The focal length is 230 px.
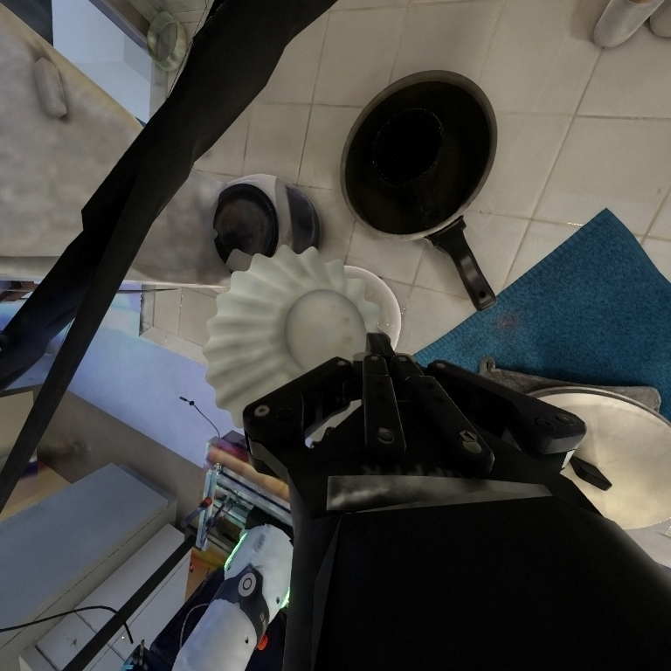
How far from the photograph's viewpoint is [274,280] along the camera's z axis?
19.9 cm

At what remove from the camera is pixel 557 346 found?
0.974 ft

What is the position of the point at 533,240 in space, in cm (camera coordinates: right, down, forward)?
(25.0, -12.0, 29.0)

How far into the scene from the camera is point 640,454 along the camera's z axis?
237 millimetres

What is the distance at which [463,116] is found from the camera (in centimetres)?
27.2

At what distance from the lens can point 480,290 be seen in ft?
0.885

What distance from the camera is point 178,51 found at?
395mm

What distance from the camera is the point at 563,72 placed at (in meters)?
0.259

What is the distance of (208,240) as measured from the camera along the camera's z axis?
37.4 centimetres

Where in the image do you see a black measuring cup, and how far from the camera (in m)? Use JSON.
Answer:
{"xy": [411, 150], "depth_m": 0.312}

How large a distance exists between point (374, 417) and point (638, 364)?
401mm

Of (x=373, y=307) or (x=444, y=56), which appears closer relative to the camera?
(x=373, y=307)

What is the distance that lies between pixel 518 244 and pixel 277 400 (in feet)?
1.178

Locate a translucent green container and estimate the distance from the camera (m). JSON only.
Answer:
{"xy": [164, 29], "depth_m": 0.407}

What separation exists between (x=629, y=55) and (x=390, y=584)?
19.42 inches

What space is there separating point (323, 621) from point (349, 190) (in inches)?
14.49

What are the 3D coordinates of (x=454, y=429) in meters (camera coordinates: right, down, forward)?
(0.038, 0.030, 0.073)

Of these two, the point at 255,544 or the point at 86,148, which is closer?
the point at 86,148

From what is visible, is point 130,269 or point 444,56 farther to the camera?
point 444,56
